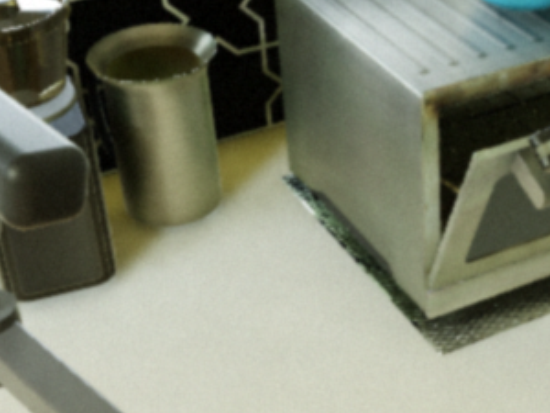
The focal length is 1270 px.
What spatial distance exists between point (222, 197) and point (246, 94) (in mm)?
146

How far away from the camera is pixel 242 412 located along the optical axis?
1.100 meters

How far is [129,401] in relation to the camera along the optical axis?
112.6cm

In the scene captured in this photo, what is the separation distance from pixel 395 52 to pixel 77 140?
1.011 ft

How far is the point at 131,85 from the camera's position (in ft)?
4.089

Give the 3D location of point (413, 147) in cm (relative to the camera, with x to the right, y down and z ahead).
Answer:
(11.6, -4.9, 106.0)

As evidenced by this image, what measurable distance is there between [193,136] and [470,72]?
35.9cm

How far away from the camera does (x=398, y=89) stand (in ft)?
3.456

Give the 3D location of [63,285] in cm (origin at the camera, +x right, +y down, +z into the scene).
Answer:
(-20.3, 7.6, 125.1)

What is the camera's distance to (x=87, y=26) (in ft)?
4.430

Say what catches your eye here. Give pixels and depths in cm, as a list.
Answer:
- metal canister [175, 136]: 129.0 cm

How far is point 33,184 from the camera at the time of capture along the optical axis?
45.2 centimetres

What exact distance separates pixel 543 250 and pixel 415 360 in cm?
15.7

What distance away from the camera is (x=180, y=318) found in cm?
121.7

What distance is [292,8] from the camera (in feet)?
4.025
